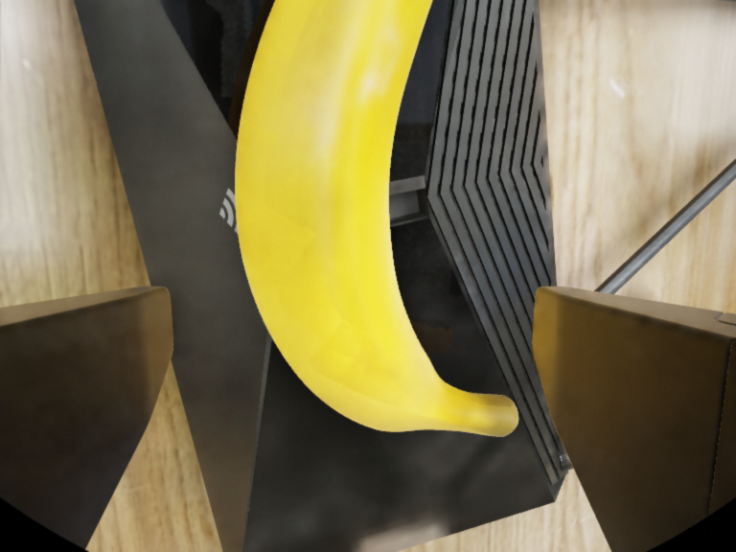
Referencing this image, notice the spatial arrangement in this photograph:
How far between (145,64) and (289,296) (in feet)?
0.242

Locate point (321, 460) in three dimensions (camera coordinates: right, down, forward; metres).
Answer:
(-0.015, 0.061, 0.244)

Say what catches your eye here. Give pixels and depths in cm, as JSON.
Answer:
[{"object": "toy banana", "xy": [288, 229], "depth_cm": 17.3}]

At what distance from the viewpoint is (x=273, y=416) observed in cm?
23.3

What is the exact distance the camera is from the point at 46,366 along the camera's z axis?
76 mm

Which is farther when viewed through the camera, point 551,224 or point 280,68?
point 551,224

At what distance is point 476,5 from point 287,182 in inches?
3.43

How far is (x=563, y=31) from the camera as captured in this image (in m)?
0.262

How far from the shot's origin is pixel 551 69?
0.265m

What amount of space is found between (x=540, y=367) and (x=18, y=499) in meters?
0.070

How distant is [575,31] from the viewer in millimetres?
263

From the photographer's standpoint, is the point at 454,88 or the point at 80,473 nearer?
the point at 80,473

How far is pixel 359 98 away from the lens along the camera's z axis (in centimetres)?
16.8

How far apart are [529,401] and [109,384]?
0.644 feet

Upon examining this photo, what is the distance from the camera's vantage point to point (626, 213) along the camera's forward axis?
29.4 cm

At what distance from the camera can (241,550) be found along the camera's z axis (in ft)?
0.820

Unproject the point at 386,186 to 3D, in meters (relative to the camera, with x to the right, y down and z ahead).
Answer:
(0.005, -0.022, 0.184)

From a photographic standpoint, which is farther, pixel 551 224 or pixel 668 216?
pixel 668 216
